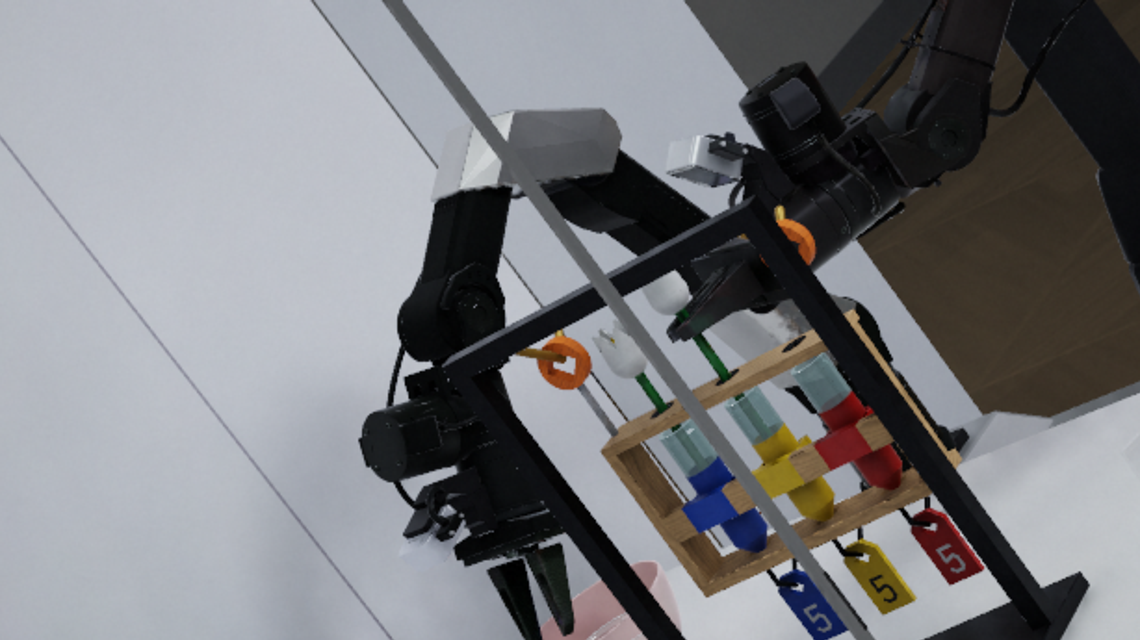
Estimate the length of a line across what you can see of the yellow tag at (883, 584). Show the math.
Physical span ≈ 5.9 cm
Edges: (852, 542), (900, 607)
Apparent span = sqrt((900 - 852)^2 + (607 - 542)^2) = 81 px
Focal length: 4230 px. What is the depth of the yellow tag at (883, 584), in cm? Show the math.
Depth = focal length * physical span / apparent span = 4230 * 5.9 / 81 = 308.1 cm
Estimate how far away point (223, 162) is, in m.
3.50
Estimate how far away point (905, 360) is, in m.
4.04
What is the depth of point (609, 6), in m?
3.89
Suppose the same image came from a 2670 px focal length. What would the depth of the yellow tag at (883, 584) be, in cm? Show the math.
Depth = focal length * physical span / apparent span = 2670 * 5.9 / 81 = 194.5 cm
